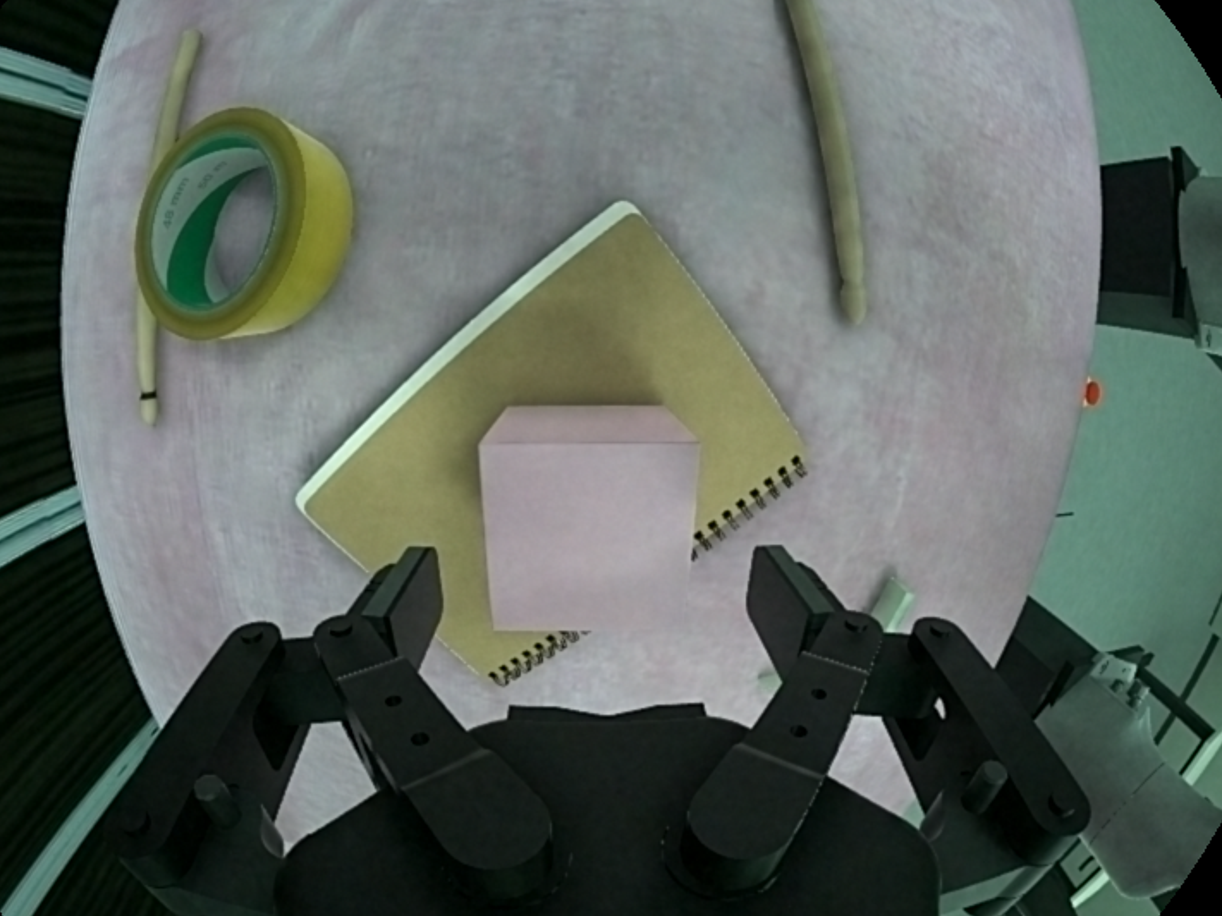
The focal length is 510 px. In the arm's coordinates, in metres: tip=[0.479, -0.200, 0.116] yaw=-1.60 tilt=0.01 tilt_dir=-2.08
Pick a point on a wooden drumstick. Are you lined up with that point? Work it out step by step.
Wooden drumstick: pixel (174, 90)
Going straight down, the gripper lands at: (593, 534)
Error right in the picture ≈ -0.231 m
Error up in the picture ≈ 0.221 m
Picture right, in the arm's axes = (cos(yaw), sin(yaw)) = (cos(-1.60), sin(-1.60)) = (-0.029, -1.000)
Picture up, in the arm's axes = (-sin(yaw), cos(yaw)) = (1.000, -0.029)
Move = error right × picture right + error up × picture up = -0.231 × (-0.029, -1.000) + 0.221 × (1.000, -0.029) = (0.228, 0.225) m
New position = tip + move = (0.479, -0.200) + (0.228, 0.225) = (0.707, 0.025) m
Distance to move = √(0.228² + 0.225²) = 0.320 m
Lined up (within 0.02 m)? 0.320 ≥ 0.02, so no
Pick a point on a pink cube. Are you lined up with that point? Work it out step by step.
Pink cube: pixel (568, 554)
Going straight down, the gripper lands at: (593, 534)
Error right in the picture ≈ -0.008 m
Error up in the picture ≈ -0.006 m
Picture right, in the arm's axes = (cos(yaw), sin(yaw)) = (cos(-1.60), sin(-1.60)) = (-0.029, -1.000)
Picture up, in the arm's axes = (-sin(yaw), cos(yaw)) = (1.000, -0.029)
Move = error right × picture right + error up × picture up = -0.008 × (-0.029, -1.000) + (-0.006) × (1.000, -0.029) = (-0.006, 0.008) m
New position = tip + move = (0.479, -0.200) + (-0.006, 0.008) = (0.473, -0.192) m
Distance to move = √((-0.006)² + 0.008²) = 0.010 m
Lined up (within 0.02 m)? 0.010 < 0.02, so yes
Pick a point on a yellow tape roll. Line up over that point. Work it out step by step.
Yellow tape roll: pixel (167, 210)
Going straight down, the gripper lands at: (593, 534)
Error right in the picture ≈ -0.195 m
Error up in the picture ≈ 0.135 m
Picture right, in the arm's axes = (cos(yaw), sin(yaw)) = (cos(-1.60), sin(-1.60)) = (-0.029, -1.000)
Picture up, in the arm's axes = (-sin(yaw), cos(yaw)) = (1.000, -0.029)
Move = error right × picture right + error up × picture up = -0.195 × (-0.029, -1.000) + 0.135 × (1.000, -0.029) = (0.141, 0.191) m
New position = tip + move = (0.479, -0.200) + (0.141, 0.191) = (0.620, -0.009) m
Distance to move = √(0.141² + 0.191²) = 0.237 m
Lined up to begin with (within 0.02 m)? 0.237 ≥ 0.02, so no
